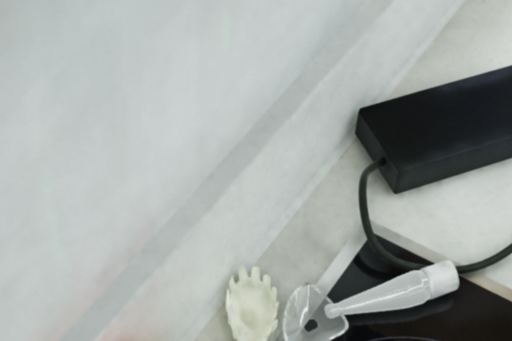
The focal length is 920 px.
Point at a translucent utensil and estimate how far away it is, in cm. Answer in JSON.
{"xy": [310, 298], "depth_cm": 62.5}
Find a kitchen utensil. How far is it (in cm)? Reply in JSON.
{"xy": [248, 300], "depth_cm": 62.9}
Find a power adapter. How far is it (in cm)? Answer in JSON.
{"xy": [441, 115], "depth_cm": 70.5}
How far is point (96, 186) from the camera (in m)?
0.45
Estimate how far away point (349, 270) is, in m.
0.64
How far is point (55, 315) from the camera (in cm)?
47.4
